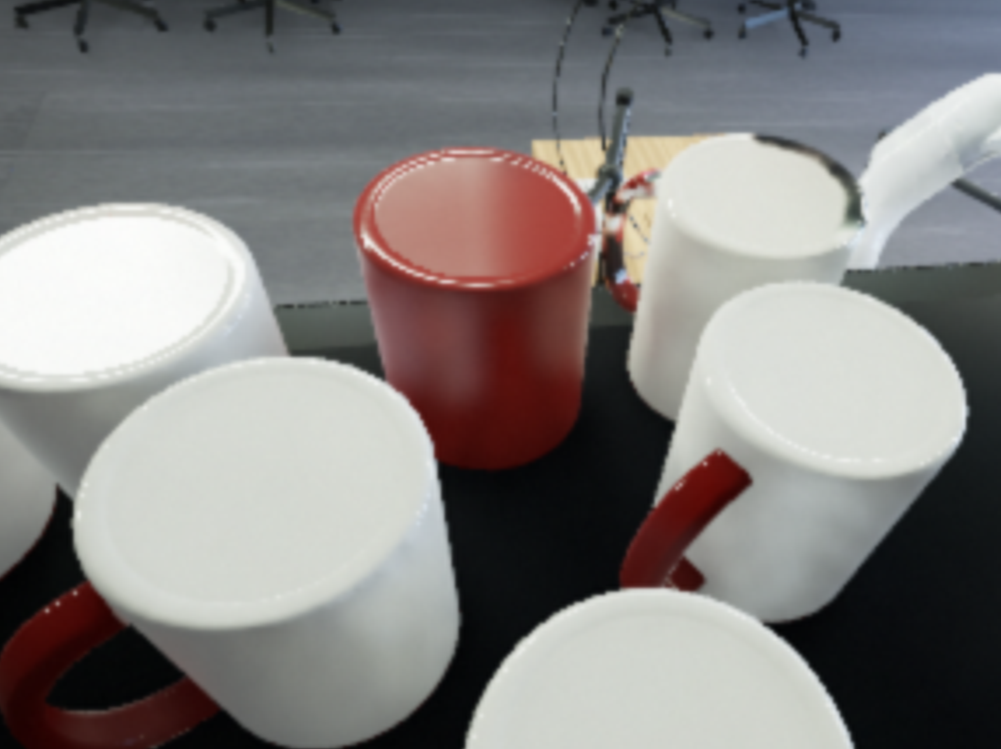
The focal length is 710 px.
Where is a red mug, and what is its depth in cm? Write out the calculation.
Location: (481, 379)
Edges: (476, 147), (476, 468)
Span in pixels = 468 - 147 = 321 px
Actual span ~ 12.0 cm
Distance = focal length * actual span / span in pixels = 710 * 12.0 / 321 = 26.5 cm
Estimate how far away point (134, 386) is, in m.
0.187
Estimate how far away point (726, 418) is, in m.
0.200
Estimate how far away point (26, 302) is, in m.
0.198
